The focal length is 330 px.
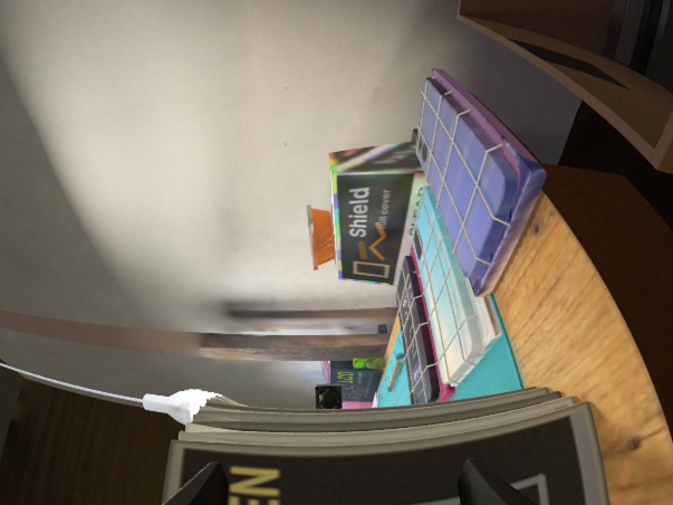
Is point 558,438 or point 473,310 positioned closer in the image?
point 558,438

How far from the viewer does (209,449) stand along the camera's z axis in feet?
0.302

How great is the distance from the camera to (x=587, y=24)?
0.577ft

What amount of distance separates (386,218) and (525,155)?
20.8cm

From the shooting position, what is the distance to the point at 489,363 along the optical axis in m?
0.192

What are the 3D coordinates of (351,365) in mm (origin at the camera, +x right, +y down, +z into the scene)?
(28, 220, 614)

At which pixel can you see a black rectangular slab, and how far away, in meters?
[410,306], 0.341 meters

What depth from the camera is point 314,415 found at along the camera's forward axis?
0.125 meters

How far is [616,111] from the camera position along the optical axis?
0.081 m

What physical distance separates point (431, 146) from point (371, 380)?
520 mm

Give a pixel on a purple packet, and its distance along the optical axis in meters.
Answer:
(527, 171), 0.136 meters

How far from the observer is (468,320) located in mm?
206

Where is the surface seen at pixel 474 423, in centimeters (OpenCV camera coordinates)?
(5.3, 6.5, 10.6)

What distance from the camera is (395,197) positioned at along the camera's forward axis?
0.324 meters

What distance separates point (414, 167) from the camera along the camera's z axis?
0.305 metres

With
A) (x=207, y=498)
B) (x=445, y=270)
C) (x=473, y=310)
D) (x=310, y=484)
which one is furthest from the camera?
(x=445, y=270)

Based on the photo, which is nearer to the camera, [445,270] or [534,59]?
[534,59]

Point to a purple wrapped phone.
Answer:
(473, 182)

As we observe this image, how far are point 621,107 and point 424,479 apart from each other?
154 mm

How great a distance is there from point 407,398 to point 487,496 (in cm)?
36.7
